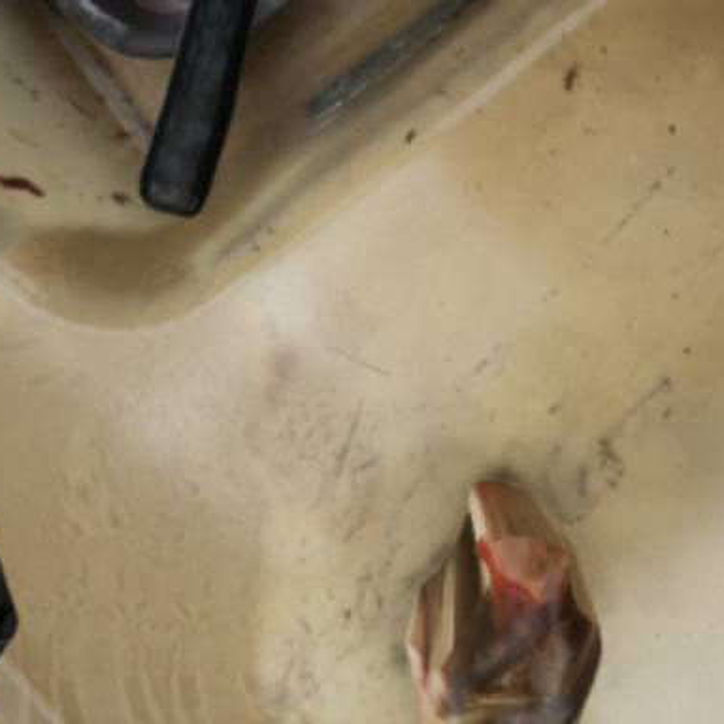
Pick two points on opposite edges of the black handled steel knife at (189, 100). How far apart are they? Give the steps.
Real span: about 2.6 cm
Opposite edges: (164, 93), (233, 113)
Apparent span = sqrt((233 - 164)^2 + (113 - 93)^2) = 72 px
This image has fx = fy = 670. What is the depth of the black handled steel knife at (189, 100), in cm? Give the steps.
Distance = focal length * real span / apparent span = 670 * 2.6 / 72 = 24.2 cm
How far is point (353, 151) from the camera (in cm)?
25.2
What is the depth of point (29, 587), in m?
0.270
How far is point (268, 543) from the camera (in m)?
0.269
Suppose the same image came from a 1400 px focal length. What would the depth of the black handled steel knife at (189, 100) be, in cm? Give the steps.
Distance = focal length * real span / apparent span = 1400 * 2.6 / 72 = 50.6 cm
